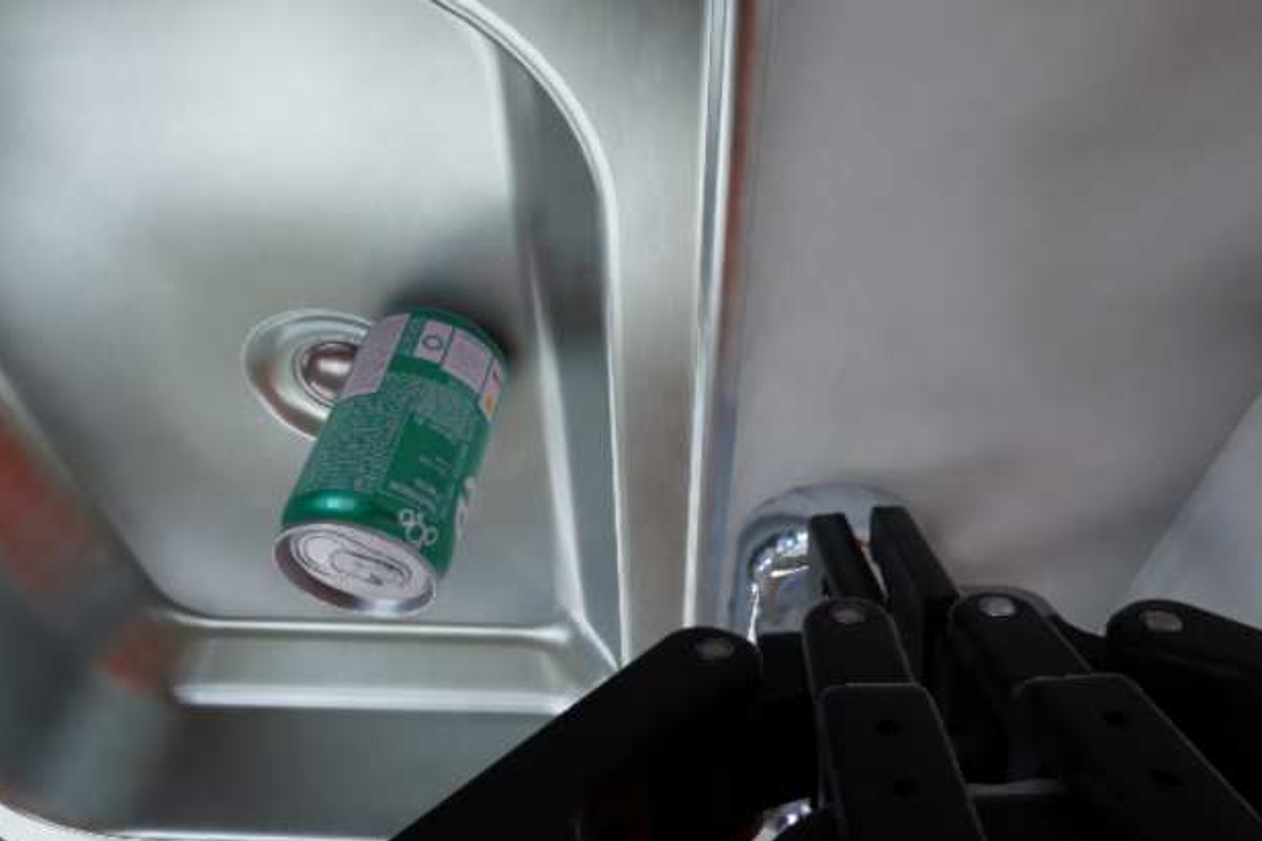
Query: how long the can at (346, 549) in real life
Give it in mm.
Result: 112
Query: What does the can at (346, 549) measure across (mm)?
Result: 56
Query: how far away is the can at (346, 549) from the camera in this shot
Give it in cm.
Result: 29.5
